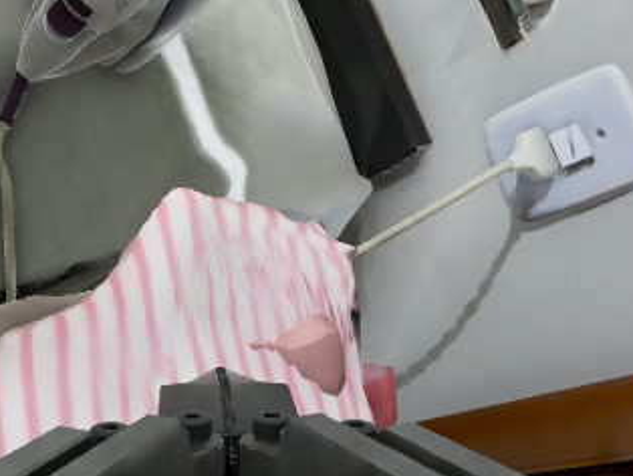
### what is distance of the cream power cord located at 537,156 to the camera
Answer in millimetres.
704 millimeters

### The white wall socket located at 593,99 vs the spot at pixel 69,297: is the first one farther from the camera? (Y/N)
Y

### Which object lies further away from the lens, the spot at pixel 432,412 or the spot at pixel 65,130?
The spot at pixel 432,412

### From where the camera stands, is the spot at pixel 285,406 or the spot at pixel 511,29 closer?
The spot at pixel 285,406

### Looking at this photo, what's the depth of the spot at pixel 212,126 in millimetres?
778 millimeters

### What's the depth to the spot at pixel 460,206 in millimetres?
800 millimeters

